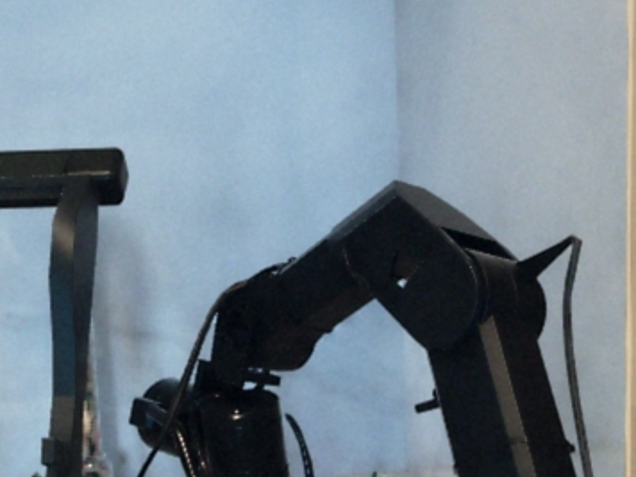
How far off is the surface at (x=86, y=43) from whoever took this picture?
Approximately 1.41 m.
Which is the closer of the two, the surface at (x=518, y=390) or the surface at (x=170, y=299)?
The surface at (x=518, y=390) is nearer.
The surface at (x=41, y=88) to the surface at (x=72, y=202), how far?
That's roughly 0.66 m.
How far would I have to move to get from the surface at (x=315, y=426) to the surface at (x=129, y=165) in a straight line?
Estimated: 0.37 m.
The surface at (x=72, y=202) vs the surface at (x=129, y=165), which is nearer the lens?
The surface at (x=72, y=202) is closer.
